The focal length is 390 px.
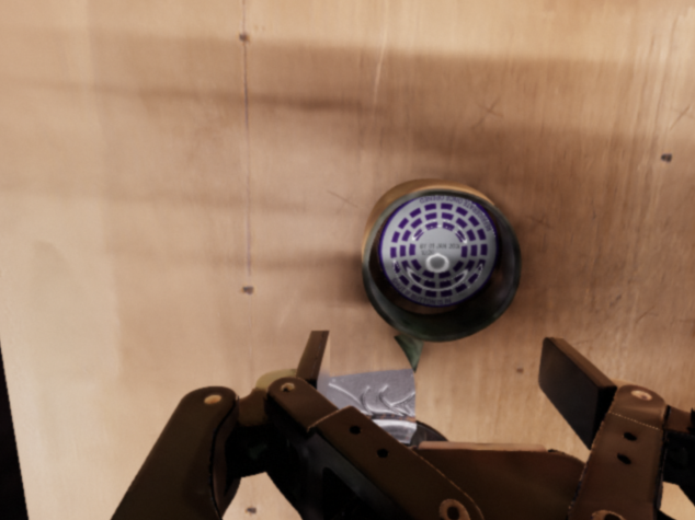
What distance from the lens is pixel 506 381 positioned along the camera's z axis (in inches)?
9.30

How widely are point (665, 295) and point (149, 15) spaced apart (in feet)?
1.046

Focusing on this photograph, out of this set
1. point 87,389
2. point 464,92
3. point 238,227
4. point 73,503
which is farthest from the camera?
point 73,503

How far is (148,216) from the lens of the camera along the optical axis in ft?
0.733

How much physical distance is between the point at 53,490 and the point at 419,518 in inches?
12.19

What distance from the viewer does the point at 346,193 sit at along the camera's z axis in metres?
0.214

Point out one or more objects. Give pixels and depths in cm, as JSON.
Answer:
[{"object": "short round cylinder", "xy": [492, 301], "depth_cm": 20.9}]

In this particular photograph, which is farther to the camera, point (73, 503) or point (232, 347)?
point (73, 503)

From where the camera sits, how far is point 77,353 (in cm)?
24.7

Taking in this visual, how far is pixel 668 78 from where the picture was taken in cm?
18.9

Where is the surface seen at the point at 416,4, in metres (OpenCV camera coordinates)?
(0.034, -0.128, 0.188)

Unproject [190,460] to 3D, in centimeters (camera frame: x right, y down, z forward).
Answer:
(-3.2, 4.1, 8.4)

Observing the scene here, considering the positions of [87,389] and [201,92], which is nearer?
[201,92]

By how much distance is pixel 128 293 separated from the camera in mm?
236

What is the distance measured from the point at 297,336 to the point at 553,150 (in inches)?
7.00

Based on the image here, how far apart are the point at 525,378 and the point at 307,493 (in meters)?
0.186

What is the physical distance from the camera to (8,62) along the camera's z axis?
208 mm

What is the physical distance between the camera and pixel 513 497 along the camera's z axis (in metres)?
0.077
